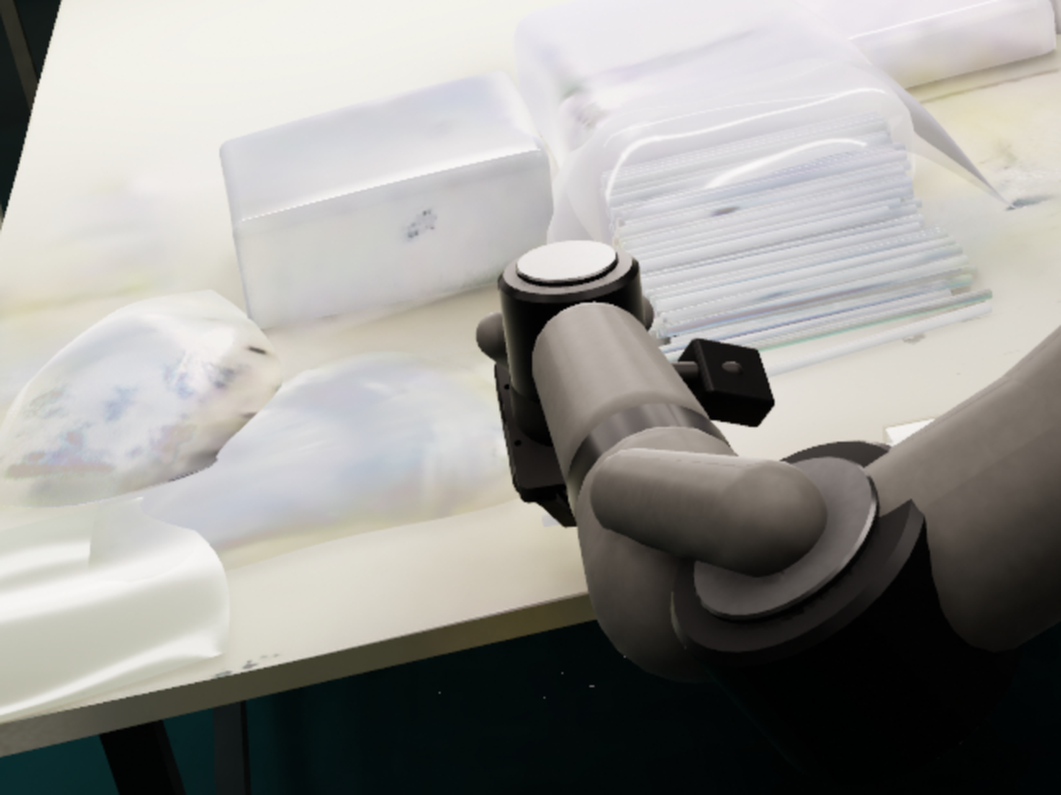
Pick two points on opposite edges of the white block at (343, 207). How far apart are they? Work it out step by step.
True size ~ 24.5 cm
Opposite edges: (232, 230), (549, 165)
Size in pixels = sqrt((549 - 232)**2 + (230 - 165)**2) = 324 px
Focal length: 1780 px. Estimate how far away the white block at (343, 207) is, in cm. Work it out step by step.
Distance from the camera = focal length * true size / size in pixels = 1780 * 24.5 / 324 = 134.6 cm
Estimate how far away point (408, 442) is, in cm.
115.7
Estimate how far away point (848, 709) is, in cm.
50.7
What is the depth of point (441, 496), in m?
1.10
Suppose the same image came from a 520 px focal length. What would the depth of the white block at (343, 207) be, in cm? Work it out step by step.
Distance from the camera = focal length * true size / size in pixels = 520 * 24.5 / 324 = 39.3 cm
